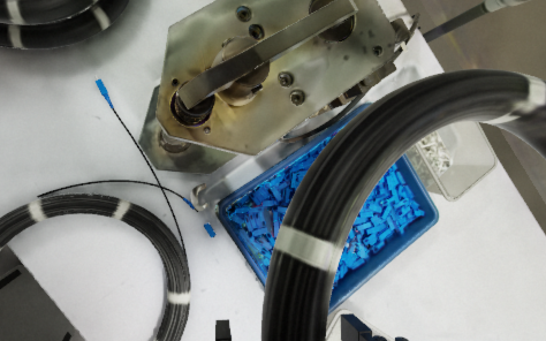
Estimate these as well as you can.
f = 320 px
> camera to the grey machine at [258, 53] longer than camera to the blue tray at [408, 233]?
no
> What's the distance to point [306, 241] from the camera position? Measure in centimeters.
~15.2 centimeters
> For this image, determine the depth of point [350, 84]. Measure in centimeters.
~32.7 centimeters
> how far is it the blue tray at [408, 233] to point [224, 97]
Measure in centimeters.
~44.2 centimeters
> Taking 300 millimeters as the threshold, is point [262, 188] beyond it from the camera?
yes
